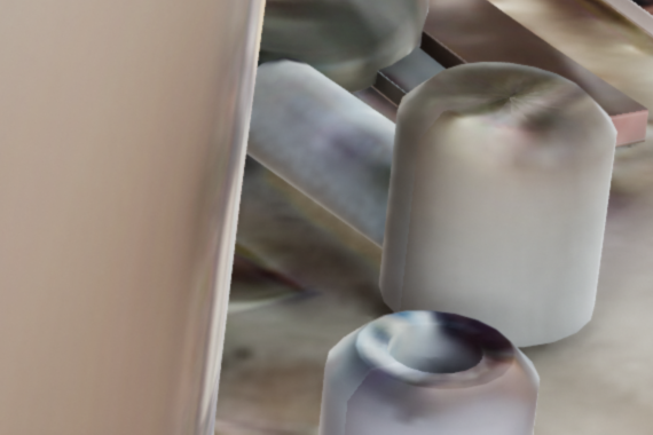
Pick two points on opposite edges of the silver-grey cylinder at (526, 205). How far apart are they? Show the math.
Actual span ≈ 4.3 cm
Opposite edges: (389, 188), (605, 216)
Apparent span = √((605 - 389)² + (216 - 188)²) = 218 px
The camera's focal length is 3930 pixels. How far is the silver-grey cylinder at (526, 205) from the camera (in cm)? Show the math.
Distance from the camera = focal length × actual span / apparent span = 3930 × 4.3 / 218 = 77.5 cm
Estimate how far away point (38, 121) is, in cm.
61.0
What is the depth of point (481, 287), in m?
0.771
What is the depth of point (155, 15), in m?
0.620
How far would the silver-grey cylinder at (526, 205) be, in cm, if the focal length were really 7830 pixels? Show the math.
Distance from the camera = focal length × actual span / apparent span = 7830 × 4.3 / 218 = 154.4 cm
